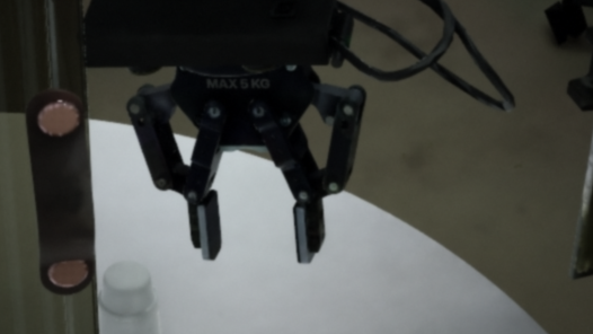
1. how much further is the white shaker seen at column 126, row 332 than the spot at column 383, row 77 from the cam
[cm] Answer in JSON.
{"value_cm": 27}
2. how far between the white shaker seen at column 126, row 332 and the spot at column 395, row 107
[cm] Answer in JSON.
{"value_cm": 150}
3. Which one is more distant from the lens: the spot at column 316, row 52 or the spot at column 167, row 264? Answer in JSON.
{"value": "spot at column 167, row 264"}
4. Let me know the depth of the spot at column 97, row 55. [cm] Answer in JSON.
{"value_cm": 99}
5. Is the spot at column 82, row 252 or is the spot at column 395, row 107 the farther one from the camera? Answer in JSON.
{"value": "spot at column 395, row 107"}
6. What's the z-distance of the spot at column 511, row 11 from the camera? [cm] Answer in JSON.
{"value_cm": 283}
